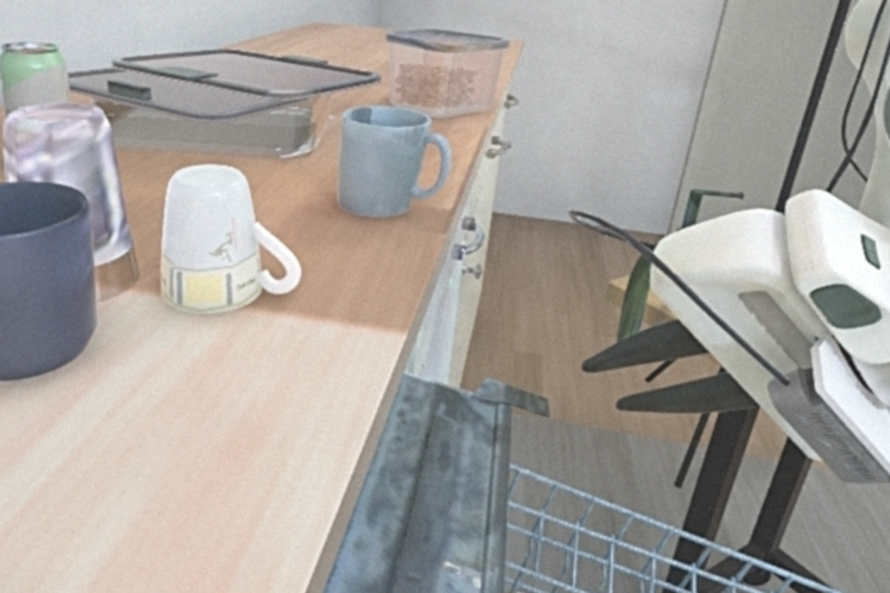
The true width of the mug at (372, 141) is 11 centimeters.
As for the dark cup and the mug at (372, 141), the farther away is the mug.
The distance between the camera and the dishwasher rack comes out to 54 centimeters.
